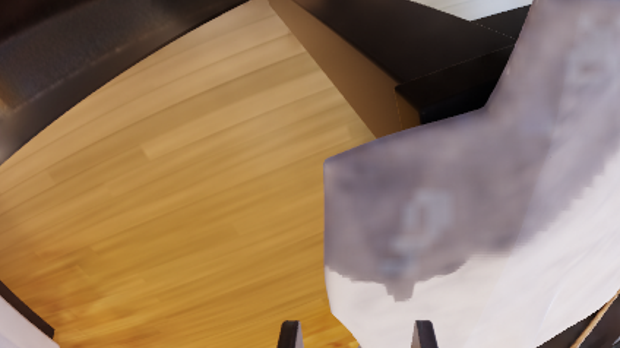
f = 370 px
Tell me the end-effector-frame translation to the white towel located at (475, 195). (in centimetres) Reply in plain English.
Approximately 4.1cm right, 5.6cm up and 0.9cm forward.
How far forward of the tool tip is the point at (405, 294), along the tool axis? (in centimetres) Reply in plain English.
The point at (405, 294): 2.1cm.
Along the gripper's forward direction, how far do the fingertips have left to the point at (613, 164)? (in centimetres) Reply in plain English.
Approximately 3.2cm.
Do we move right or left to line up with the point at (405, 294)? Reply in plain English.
Right for the point at (405, 294).
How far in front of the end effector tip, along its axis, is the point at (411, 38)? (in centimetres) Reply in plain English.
10.4cm.
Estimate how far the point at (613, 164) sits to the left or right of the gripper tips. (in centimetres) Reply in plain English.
It's 12.3cm right.
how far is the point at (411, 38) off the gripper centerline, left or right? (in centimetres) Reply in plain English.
That's 3.2cm right.
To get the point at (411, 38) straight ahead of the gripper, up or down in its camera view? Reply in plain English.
Up in the wrist-cam view.
